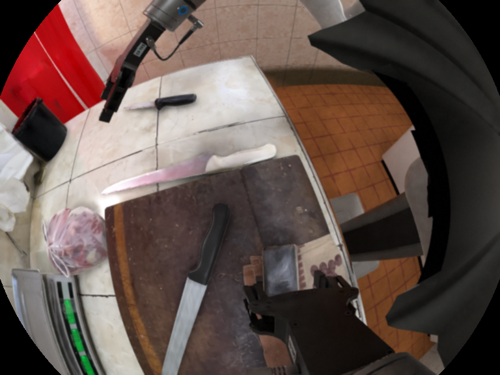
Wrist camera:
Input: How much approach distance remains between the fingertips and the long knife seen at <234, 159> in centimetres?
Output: 15 cm
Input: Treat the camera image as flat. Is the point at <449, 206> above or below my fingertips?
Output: above
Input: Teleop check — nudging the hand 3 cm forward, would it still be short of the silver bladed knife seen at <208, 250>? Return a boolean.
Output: true
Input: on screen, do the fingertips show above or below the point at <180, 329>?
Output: above
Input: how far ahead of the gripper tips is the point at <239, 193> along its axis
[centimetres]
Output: 11 cm
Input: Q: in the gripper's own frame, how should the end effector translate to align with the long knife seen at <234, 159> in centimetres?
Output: left by 7 cm; up by 17 cm
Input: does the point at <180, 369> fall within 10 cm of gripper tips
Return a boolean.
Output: false
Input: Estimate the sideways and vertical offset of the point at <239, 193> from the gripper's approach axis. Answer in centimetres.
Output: left by 6 cm; up by 11 cm
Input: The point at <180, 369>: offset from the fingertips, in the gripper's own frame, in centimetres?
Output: left by 16 cm; down by 20 cm; forward by 3 cm
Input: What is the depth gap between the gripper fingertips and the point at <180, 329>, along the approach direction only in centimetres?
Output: 5 cm
